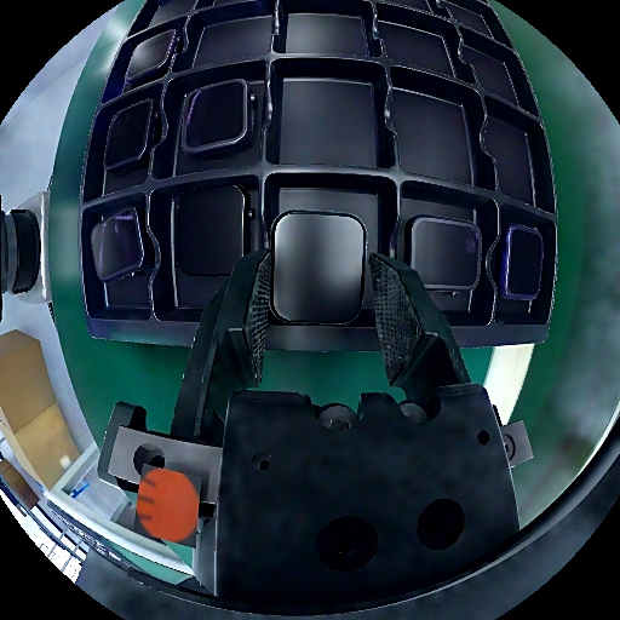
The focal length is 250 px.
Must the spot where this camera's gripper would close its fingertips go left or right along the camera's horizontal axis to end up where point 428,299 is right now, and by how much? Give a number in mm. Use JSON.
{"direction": "right", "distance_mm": 29}

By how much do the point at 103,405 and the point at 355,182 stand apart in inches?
10.02

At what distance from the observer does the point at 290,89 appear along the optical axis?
0.10 m

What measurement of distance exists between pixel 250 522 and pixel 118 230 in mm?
153

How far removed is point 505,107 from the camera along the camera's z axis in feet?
0.27

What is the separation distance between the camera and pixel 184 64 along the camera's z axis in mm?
87

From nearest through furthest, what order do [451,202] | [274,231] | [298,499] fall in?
[298,499]
[274,231]
[451,202]

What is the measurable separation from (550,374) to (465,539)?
0.25 m

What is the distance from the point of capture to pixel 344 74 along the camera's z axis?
0.09 metres

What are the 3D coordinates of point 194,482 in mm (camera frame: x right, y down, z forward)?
(-15, 23, 25)

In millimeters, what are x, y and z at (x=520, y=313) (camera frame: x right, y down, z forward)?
(145, 2, 129)

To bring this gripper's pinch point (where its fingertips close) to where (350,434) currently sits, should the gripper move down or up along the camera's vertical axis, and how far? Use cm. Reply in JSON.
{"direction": "down", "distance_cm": 3.6}

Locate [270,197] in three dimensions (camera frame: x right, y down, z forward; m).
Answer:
(-0.019, -0.053, 0.108)

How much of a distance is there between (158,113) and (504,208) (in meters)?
0.21

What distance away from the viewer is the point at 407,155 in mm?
110

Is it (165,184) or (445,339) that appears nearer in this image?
(445,339)

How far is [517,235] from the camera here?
0.350 feet

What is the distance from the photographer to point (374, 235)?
0.396 ft

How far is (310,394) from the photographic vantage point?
14.6cm

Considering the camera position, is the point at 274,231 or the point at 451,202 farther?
the point at 451,202

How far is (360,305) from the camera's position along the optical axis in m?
0.10

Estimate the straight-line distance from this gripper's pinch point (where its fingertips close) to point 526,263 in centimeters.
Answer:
13.0

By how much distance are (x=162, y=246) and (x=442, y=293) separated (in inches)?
6.20

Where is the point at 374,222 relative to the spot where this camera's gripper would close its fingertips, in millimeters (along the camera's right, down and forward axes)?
(30, -22, 18)

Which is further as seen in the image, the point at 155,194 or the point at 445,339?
the point at 155,194

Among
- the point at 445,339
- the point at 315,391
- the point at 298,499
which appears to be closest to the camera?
the point at 298,499

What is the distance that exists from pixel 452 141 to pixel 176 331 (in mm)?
188
